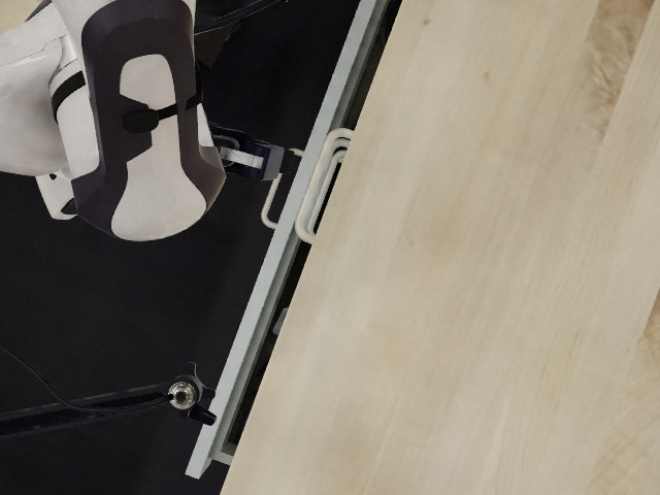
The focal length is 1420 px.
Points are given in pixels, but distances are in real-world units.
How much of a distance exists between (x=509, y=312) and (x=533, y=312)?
19 millimetres

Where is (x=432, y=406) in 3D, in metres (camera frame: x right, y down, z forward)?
(0.084, 0.130, 1.161)

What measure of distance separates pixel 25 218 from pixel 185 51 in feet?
4.298

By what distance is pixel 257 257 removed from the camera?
2.041 m

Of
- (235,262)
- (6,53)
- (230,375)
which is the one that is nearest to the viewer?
(6,53)

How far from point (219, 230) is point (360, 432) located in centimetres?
91.6

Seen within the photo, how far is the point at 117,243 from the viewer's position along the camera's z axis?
2.044m

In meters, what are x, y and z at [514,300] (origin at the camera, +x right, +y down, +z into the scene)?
(0.150, 0.043, 1.161)

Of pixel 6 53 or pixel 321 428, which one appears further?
pixel 321 428

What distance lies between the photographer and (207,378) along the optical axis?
2.040m

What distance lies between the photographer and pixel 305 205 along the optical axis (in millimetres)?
1280

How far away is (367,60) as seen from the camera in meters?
1.894

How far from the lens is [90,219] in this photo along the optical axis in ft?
3.044

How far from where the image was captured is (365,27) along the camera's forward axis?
1786 mm

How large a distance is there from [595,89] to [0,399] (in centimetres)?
117.3

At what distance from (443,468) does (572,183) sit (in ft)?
0.840

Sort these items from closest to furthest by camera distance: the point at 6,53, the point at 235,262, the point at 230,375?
the point at 6,53, the point at 230,375, the point at 235,262

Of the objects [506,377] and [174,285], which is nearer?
[506,377]

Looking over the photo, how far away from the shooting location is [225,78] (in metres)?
2.045

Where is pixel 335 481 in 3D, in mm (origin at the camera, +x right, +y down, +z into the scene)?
(5, 191, 1161)

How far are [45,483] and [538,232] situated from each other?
3.641 feet

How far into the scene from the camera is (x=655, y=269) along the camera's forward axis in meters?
1.159

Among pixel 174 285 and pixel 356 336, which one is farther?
pixel 174 285
